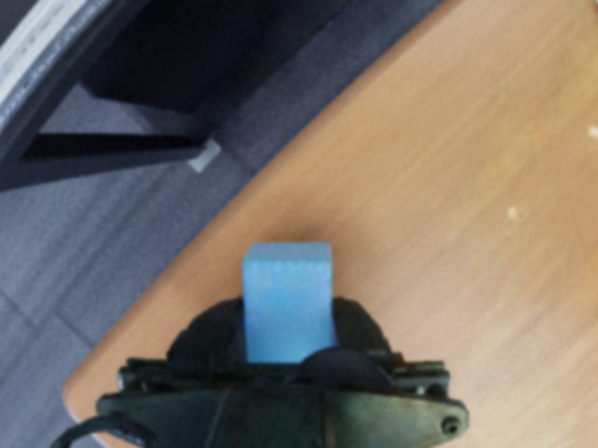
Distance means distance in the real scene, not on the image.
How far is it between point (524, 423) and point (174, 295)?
0.568 feet

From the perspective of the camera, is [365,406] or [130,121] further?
[130,121]

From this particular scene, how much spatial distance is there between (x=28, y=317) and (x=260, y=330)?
988mm

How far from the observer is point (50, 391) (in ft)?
3.217

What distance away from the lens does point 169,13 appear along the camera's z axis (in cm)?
38.8

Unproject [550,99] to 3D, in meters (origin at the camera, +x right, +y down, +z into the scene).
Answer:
(0.103, -0.053, 0.181)

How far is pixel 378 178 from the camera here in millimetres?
189

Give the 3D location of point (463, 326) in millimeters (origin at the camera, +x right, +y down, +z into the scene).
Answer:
(70, 43, 198)

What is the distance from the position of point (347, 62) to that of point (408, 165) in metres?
0.714

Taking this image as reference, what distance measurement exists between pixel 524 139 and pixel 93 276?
0.912 meters

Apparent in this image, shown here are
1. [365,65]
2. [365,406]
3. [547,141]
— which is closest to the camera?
[365,406]

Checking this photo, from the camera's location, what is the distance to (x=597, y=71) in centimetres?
17.8

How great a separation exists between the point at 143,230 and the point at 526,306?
0.819 meters

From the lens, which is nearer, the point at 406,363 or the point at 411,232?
the point at 406,363

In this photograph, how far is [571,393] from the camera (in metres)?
0.202

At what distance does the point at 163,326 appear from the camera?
203 millimetres

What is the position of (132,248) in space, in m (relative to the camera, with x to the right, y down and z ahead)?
(-0.323, 0.046, 0.918)

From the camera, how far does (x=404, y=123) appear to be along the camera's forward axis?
7.30 inches

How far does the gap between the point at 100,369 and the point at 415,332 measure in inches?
5.61

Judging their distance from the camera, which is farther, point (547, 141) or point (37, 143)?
point (37, 143)

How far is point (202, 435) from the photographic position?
0.120m

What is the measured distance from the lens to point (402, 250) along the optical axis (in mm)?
194

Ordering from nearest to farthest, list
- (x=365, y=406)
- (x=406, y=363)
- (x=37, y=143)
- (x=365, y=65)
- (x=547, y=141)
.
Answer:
1. (x=365, y=406)
2. (x=406, y=363)
3. (x=547, y=141)
4. (x=37, y=143)
5. (x=365, y=65)
